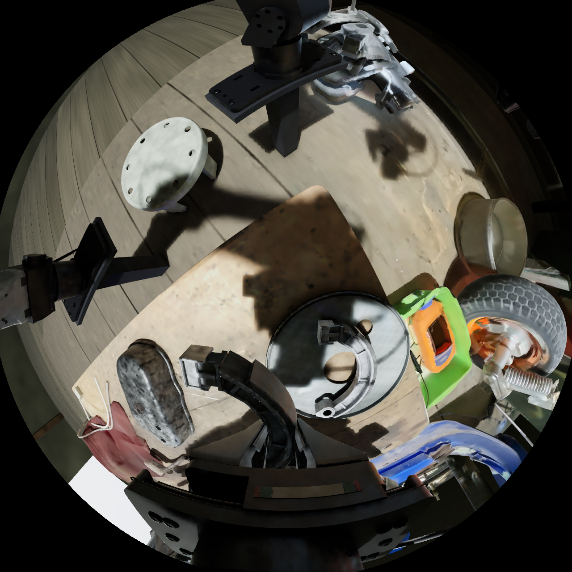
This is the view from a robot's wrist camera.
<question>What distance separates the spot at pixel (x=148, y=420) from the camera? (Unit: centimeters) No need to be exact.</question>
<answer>21 cm.</answer>
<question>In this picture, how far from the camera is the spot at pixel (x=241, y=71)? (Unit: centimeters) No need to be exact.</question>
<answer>16 cm.</answer>
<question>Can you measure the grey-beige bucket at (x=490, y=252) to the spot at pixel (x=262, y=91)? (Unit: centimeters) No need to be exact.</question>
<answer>54 cm.</answer>
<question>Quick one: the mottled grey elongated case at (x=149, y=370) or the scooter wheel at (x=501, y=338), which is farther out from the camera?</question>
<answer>The scooter wheel.</answer>
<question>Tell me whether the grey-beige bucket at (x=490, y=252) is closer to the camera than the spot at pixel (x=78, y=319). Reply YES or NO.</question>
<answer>NO.</answer>
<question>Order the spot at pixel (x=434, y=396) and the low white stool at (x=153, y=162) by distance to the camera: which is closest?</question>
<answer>The low white stool at (x=153, y=162).</answer>
